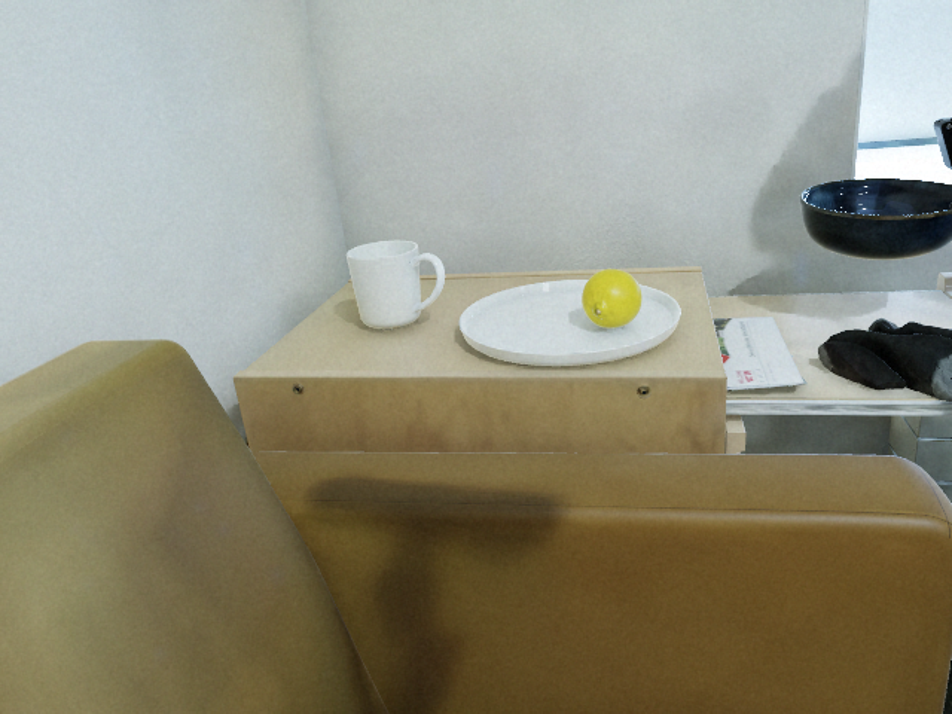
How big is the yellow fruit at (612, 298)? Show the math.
Real span: about 6.9 cm
Edge pixels: (581, 298), (642, 298)
Span in pixels = 642 - 581 = 61 px
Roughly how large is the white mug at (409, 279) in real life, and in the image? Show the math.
Real span: about 12.0 cm
Edge pixels: (354, 292), (444, 272)
Span in pixels = sqrt((444 - 354)^2 + (292 - 272)^2) = 92 px
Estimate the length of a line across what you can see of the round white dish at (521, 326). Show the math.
Real span: about 26.1 cm
Edge pixels: (460, 322), (677, 322)
Span in pixels = 677 - 460 = 217 px
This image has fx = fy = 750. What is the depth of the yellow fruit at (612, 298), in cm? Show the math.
Depth = focal length * real span / span in pixels = 750 * 6.9 / 61 = 84.8 cm
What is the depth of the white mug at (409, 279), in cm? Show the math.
Depth = focal length * real span / span in pixels = 750 * 12.0 / 92 = 97.8 cm
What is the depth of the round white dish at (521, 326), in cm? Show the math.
Depth = focal length * real span / span in pixels = 750 * 26.1 / 217 = 90.2 cm
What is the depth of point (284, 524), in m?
0.663
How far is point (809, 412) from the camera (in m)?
0.771
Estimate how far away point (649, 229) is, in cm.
119.2
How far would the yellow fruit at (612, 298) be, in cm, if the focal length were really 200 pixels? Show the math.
Depth = focal length * real span / span in pixels = 200 * 6.9 / 61 = 22.6 cm
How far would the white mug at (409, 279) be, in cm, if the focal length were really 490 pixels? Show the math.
Depth = focal length * real span / span in pixels = 490 * 12.0 / 92 = 63.9 cm
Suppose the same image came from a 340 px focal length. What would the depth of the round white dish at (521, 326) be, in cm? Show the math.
Depth = focal length * real span / span in pixels = 340 * 26.1 / 217 = 40.9 cm
